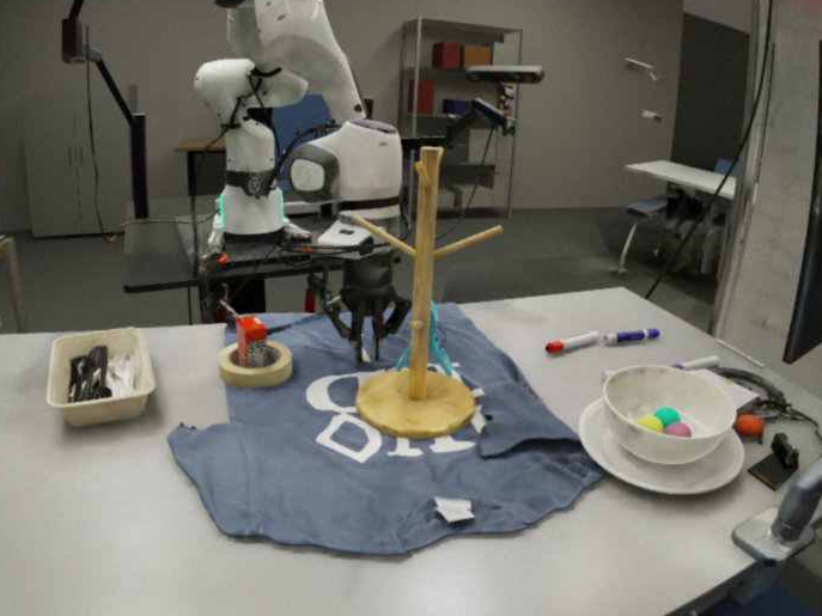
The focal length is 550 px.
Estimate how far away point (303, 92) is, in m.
1.166
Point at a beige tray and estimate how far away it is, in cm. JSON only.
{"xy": [72, 349], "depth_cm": 73.1}
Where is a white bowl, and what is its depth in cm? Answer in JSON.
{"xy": [664, 390], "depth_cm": 70.6}
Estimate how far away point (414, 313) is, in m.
0.690
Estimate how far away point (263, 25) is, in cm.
76.0
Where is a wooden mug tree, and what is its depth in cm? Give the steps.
Pixel: (424, 394)
Edges: (425, 147), (431, 438)
Apparent size = √((431 − 425)² + (438 − 147)²) = 291 px
Actual size ≈ 35.7 cm
Distance from the camera = focal length × actual size / apparent size = 550 × 35.7 / 291 = 67.5 cm
